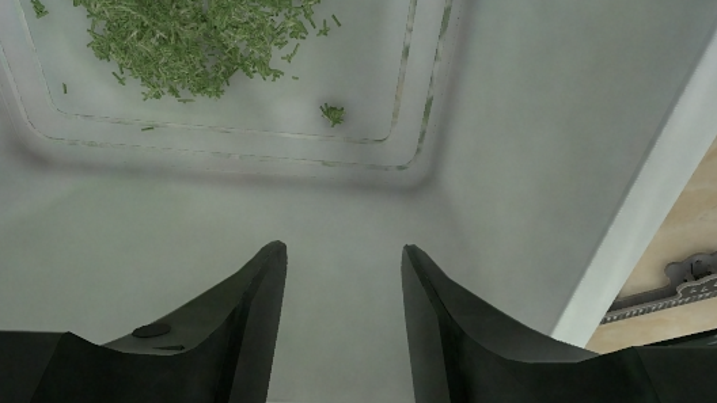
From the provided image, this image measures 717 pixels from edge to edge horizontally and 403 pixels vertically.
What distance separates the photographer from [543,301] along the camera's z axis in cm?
15.1

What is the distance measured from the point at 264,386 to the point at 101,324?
0.365ft

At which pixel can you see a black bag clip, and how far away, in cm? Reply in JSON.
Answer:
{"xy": [694, 284], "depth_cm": 30.5}

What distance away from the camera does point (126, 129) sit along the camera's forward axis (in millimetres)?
261

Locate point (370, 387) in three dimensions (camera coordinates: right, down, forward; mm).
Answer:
(5, 77, 177)

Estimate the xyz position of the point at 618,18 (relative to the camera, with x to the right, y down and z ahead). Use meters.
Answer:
(0.072, -0.051, 0.121)

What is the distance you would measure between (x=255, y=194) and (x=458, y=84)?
5.41 inches

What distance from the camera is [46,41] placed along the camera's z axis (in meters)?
0.233

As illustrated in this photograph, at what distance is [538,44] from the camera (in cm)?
16.1

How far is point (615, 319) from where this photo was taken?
344mm

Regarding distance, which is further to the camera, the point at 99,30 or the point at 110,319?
the point at 99,30

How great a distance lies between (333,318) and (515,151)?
110mm

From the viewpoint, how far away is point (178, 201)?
0.259m

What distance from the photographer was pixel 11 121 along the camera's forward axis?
25.8cm

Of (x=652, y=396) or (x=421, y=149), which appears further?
(x=421, y=149)

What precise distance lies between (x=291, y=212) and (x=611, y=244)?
177mm

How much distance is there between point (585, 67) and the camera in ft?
0.439

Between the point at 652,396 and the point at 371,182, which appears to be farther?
the point at 371,182
